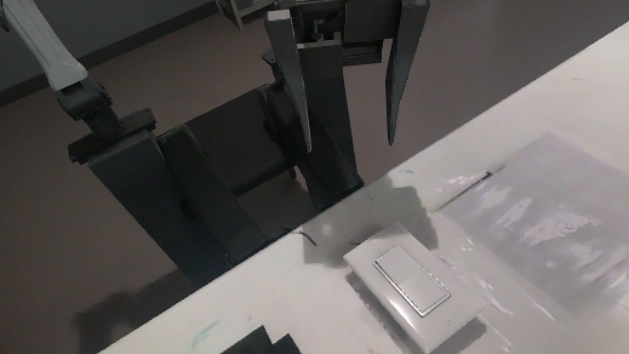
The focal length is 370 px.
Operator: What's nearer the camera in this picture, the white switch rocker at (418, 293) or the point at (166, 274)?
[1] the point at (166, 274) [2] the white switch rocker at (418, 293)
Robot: [2]
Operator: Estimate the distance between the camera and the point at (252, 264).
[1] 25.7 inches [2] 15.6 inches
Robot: [2]
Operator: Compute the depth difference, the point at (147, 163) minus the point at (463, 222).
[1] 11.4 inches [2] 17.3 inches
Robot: [2]
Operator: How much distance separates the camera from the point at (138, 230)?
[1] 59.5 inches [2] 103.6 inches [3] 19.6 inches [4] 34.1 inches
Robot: [1]
